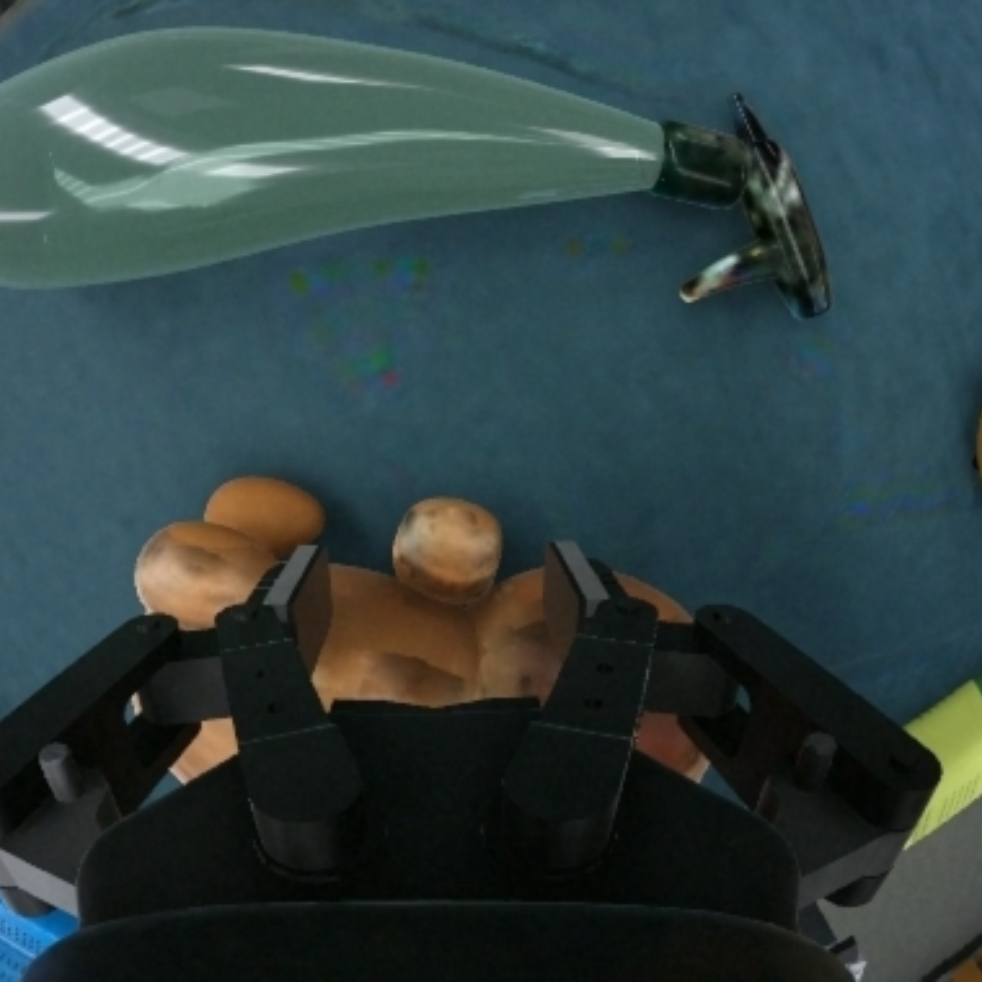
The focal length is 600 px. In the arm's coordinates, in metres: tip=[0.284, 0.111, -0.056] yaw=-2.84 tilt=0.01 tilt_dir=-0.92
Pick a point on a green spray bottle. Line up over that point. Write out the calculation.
Green spray bottle: pixel (262, 171)
Going straight down, the gripper lands at: (437, 555)
Error right in the picture ≈ -0.045 m
Error up in the picture ≈ 0.108 m
Picture right, in the arm's axes = (cos(yaw), sin(yaw)) = (cos(-2.84), sin(-2.84)) = (-0.955, -0.297)
Picture up, in the arm's axes = (-sin(yaw), cos(yaw)) = (0.297, -0.955)
Move = error right · picture right + error up · picture up = -0.045 · (-0.955, -0.297) + 0.108 · (0.297, -0.955) = (0.075, -0.090) m
New position = tip + move = (0.284, 0.111) + (0.075, -0.090) = (0.359, 0.021) m
Distance to move = √(0.075² + (-0.090)²) = 0.117 m
Lined up to begin with (within 0.02 m)? 0.117 ≥ 0.02, so no
